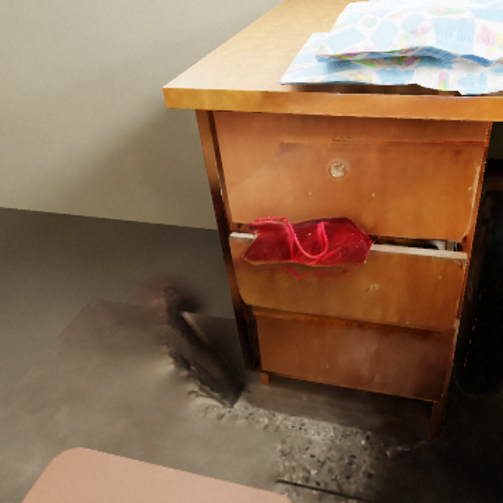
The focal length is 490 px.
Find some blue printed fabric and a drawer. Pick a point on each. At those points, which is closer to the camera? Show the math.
Blue printed fabric: pixel (390, 25), depth ≈ 53.3 cm
Drawer: pixel (424, 273), depth ≈ 72.4 cm
Compare the depths: 53.3 < 72.4
Answer: blue printed fabric
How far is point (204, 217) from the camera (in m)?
1.665
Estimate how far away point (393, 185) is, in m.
0.679
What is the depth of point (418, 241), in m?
0.757
